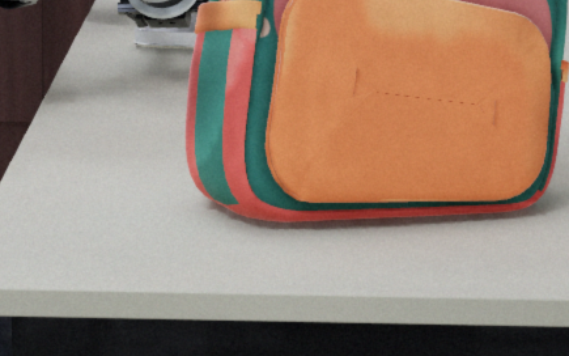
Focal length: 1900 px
Operator: Need depth of pixel x=86, y=126 from the camera. (Unit: centimetres) Leave out the unit.
Robot: 141.9
Operator: How far is pixel x=72, y=152 from where the picture was taken in centimetres? Leave out the unit.
Robot: 133.4
Operator: Tell me the distance from the camera to pixel x=204, y=333. (Unit: centimetres) Leave out the unit.
Robot: 104.9
